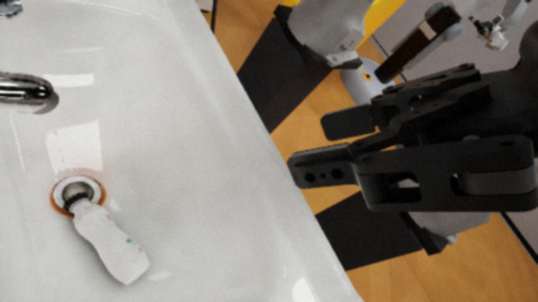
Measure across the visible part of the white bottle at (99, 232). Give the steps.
Real span ≈ 13.0 cm
Edges: (75, 206), (139, 275)
Span in the image = √((139 - 75)² + (275 - 206)²) = 94 px
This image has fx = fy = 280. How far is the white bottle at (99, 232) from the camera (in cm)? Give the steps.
Distance from the camera = focal length × real span / span in the image = 280 × 13.0 / 94 = 38.7 cm
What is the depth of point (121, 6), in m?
0.49
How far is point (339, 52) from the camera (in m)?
0.68
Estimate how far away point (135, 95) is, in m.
0.52
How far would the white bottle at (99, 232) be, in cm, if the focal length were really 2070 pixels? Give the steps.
Distance from the camera = focal length × real span / span in the image = 2070 × 13.0 / 94 = 286.3 cm
